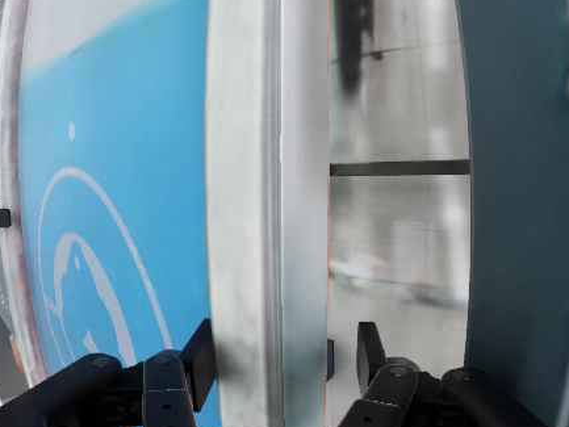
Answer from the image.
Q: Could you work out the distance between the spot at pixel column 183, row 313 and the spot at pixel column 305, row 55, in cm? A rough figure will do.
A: roughly 14 cm
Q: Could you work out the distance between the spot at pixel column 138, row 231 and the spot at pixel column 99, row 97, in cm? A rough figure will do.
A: roughly 10 cm
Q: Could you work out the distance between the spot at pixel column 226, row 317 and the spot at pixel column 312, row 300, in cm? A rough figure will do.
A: roughly 3 cm
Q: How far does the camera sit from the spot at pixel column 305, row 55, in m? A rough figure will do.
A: roughly 0.12 m
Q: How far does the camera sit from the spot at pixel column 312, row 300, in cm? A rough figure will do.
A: roughly 13 cm
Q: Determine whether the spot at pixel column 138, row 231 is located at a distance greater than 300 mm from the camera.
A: no
